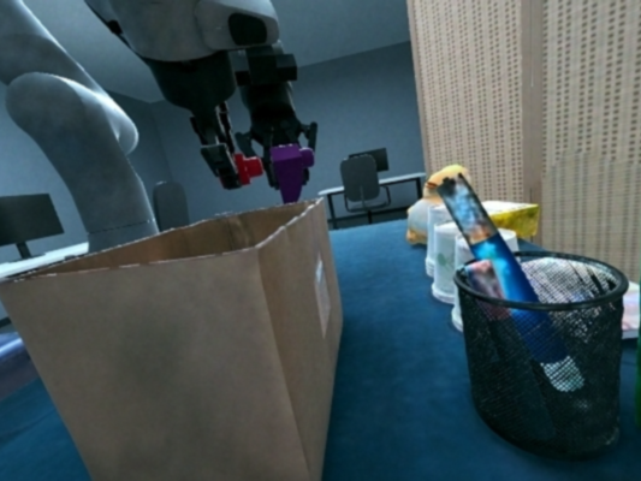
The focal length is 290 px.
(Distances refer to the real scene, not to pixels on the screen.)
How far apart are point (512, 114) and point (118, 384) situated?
131.9cm

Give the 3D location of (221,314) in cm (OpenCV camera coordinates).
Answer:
(-4.2, 3.2, 12.7)

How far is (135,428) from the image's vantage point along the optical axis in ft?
0.517

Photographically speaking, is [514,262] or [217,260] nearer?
[217,260]

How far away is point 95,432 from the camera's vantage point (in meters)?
0.162

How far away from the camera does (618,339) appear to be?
0.446ft

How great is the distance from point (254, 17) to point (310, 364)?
27.9cm

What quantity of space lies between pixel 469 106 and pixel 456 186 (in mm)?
1227

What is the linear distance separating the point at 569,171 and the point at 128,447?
126.2 centimetres

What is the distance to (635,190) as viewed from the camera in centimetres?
78.2

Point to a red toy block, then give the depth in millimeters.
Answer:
(247, 165), 400 millimeters

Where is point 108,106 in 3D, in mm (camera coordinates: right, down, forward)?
(-371, -237, 538)

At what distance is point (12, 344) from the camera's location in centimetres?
44.9

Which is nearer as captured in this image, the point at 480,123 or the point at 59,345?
the point at 59,345

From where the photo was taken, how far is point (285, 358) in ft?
0.449

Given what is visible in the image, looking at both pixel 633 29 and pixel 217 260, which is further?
pixel 633 29

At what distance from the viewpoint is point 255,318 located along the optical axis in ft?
0.414

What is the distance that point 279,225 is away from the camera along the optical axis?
0.359 m

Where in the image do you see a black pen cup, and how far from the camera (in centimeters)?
(597, 405), 13.9 centimeters

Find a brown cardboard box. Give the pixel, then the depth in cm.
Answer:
[180,390], 14.5 cm

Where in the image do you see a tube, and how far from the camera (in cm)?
[476, 233], 19.4 cm
